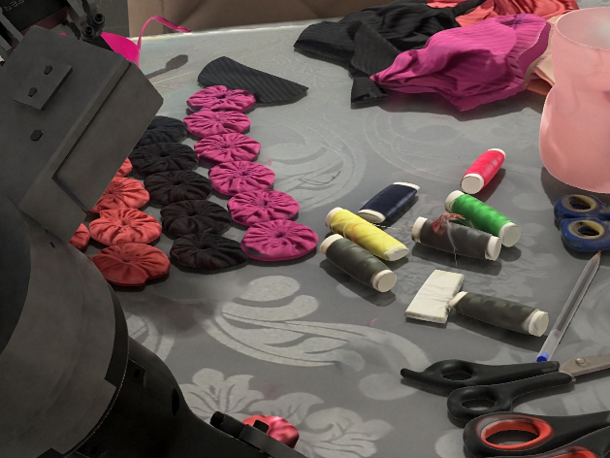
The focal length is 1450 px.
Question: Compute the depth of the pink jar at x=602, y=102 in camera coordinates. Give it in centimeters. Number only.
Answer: 100.1

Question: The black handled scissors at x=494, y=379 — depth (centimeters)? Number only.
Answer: 82.5

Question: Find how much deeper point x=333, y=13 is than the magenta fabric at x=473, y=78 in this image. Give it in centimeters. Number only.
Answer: 22.0

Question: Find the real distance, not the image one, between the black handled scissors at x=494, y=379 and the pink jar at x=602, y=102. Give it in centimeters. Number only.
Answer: 26.7

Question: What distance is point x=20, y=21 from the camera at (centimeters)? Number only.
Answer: 102.7

